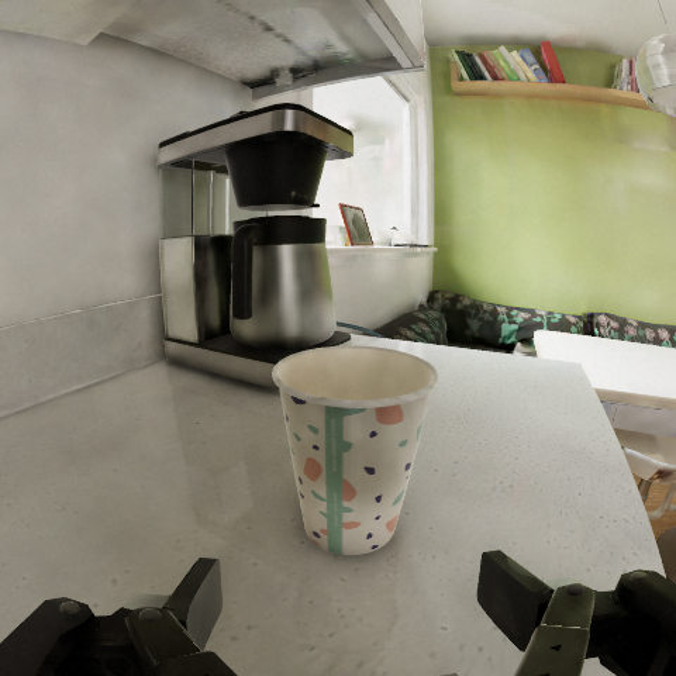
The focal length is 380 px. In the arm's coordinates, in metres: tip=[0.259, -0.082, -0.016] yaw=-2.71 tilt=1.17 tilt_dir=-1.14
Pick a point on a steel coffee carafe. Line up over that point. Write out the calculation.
Steel coffee carafe: at (282, 272)
Where the gripper would land: (350, 649)
Error right in the picture: about -0.066 m
Error up in the picture: about 0.373 m
Picture right, in the arm's axes = (cos(yaw), sin(yaw)) = (cos(-2.71), sin(-2.71)) = (-0.908, -0.418)
Picture up, in the arm's axes = (-sin(yaw), cos(yaw)) = (0.418, -0.908)
Move = error right * picture right + error up * picture up = -0.066 * (-0.908, -0.418) + 0.373 * (0.418, -0.908) = (0.216, -0.311) m
Goal = tip + move = (0.259, -0.082) + (0.216, -0.311) = (0.475, -0.393) m
Length of the move = sqrt(0.216^2 + (-0.311)^2) = 0.379 m
Lined up already (within 0.02 m)? 0.379 >= 0.02, so no
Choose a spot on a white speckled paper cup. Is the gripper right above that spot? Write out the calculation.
White speckled paper cup: at (349, 485)
Where the gripper would land: (350, 649)
Error right in the picture: about 0.000 m
Error up in the picture: about 0.060 m
Picture right, in the arm's axes = (cos(yaw), sin(yaw)) = (cos(-2.71), sin(-2.71)) = (-0.908, -0.418)
Picture up, in the arm's axes = (-sin(yaw), cos(yaw)) = (0.418, -0.908)
Move = error right * picture right + error up * picture up = 0.000 * (-0.908, -0.418) + 0.060 * (0.418, -0.908) = (0.025, -0.054) m
Goal = tip + move = (0.259, -0.082) + (0.025, -0.054) = (0.284, -0.136) m
Length of the move = sqrt(0.025^2 + (-0.054)^2) = 0.060 m
Lined up (within 0.02 m)? 0.060 >= 0.02, so no
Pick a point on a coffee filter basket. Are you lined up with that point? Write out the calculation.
Coffee filter basket: at (257, 176)
Where the gripper would land: (350, 649)
Error right in the picture: about -0.096 m
Error up in the picture: about 0.371 m
Picture right, in the arm's axes = (cos(yaw), sin(yaw)) = (cos(-2.71), sin(-2.71)) = (-0.908, -0.418)
Picture up, in the arm's axes = (-sin(yaw), cos(yaw)) = (0.418, -0.908)
Move = error right * picture right + error up * picture up = -0.096 * (-0.908, -0.418) + 0.371 * (0.418, -0.908) = (0.242, -0.297) m
Goal = tip + move = (0.259, -0.082) + (0.242, -0.297) = (0.501, -0.379) m
Length of the move = sqrt(0.242^2 + (-0.297)^2) = 0.383 m
Lined up (within 0.02 m)? 0.383 >= 0.02, so no
